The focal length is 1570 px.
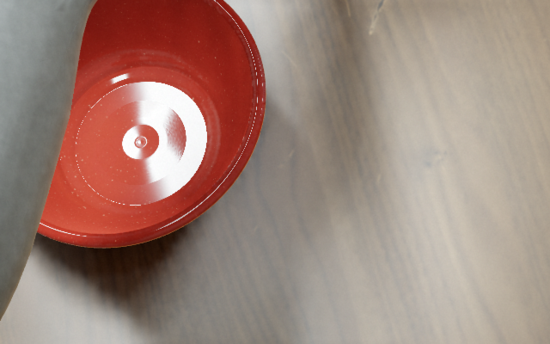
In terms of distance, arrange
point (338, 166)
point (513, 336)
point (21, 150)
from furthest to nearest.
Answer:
1. point (338, 166)
2. point (513, 336)
3. point (21, 150)

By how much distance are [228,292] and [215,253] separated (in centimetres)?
2.5

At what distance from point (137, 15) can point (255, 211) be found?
0.438 ft

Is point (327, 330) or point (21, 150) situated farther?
point (327, 330)

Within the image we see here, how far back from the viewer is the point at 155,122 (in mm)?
898

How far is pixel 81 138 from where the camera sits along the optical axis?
90.3cm

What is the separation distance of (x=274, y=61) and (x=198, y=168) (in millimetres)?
78

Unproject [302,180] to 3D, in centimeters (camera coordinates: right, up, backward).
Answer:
(1.5, -0.5, -86.9)

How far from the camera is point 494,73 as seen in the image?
34.35 inches

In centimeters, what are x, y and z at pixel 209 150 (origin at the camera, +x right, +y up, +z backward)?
(-3.7, 1.2, -88.4)

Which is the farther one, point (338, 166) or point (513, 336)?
point (338, 166)

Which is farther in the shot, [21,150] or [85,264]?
[85,264]

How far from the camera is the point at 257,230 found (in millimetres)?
862

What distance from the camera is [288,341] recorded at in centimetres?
83.3

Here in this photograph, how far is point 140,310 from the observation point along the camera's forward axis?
0.856 m

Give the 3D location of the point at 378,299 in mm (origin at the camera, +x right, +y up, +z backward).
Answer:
(55, -68, -833)

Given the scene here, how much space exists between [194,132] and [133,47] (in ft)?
0.209

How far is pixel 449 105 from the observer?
87.0 cm

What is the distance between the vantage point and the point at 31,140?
0.608 metres

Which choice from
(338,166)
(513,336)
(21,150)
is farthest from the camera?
(338,166)

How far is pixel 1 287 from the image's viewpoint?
59.6cm

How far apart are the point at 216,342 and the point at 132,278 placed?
62mm

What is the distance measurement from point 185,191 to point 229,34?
91mm
